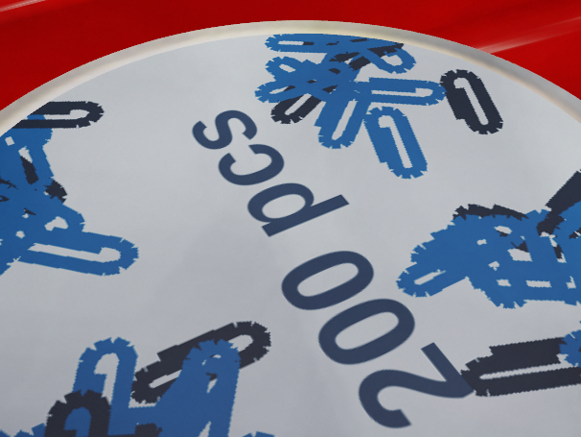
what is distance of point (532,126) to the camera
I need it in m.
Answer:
0.074 metres
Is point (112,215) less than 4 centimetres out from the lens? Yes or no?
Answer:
no
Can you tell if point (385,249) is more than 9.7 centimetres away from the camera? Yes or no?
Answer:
no
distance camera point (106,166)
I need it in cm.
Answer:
7.2 centimetres
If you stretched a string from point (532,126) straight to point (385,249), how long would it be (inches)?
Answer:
0.8 inches
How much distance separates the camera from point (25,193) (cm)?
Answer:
7.0 centimetres
